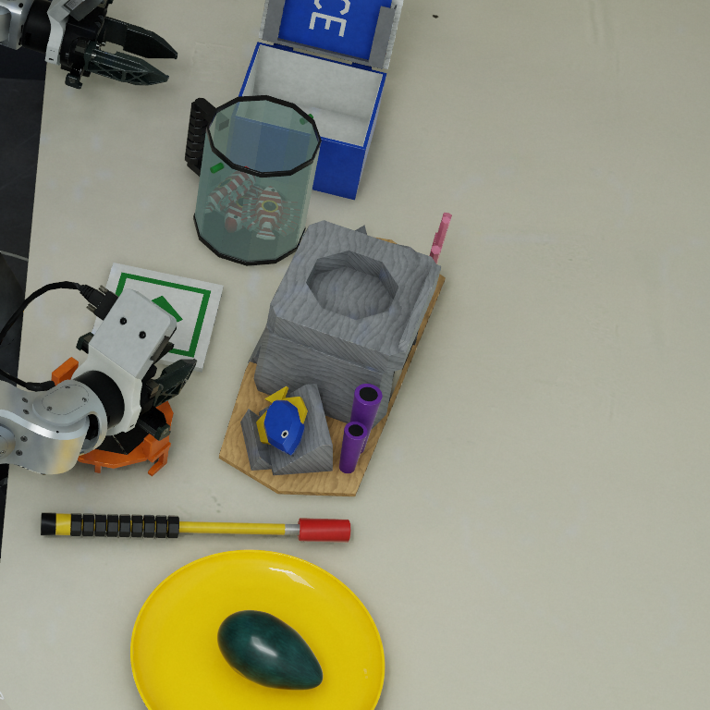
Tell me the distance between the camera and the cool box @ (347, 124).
6.8 ft

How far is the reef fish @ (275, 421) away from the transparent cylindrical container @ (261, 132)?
1.1 ft

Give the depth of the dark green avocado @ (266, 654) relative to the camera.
5.2 ft

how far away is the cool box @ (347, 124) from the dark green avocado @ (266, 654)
2.2 ft

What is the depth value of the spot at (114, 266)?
6.2 ft

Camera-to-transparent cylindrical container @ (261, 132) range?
6.4 ft

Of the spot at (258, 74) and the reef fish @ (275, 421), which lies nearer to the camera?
the reef fish @ (275, 421)

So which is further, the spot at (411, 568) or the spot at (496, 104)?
the spot at (496, 104)

